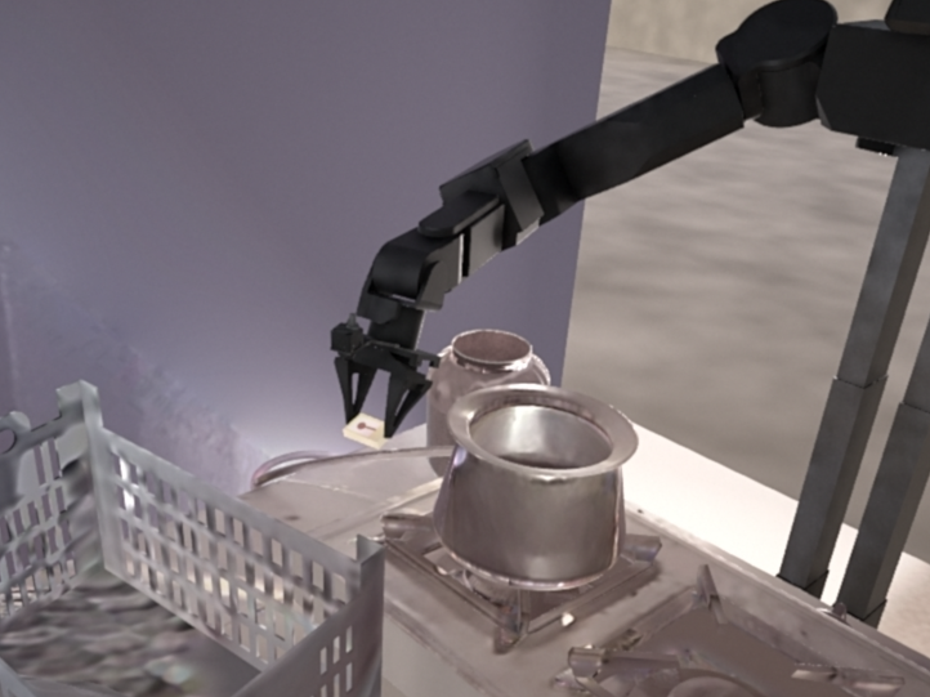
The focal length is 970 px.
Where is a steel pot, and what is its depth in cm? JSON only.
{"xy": [542, 487], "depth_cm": 78.7}
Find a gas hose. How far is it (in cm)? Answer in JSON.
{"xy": [273, 474], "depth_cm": 125.2}
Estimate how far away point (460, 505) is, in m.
0.829
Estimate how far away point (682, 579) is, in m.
0.906
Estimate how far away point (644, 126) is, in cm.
120.9
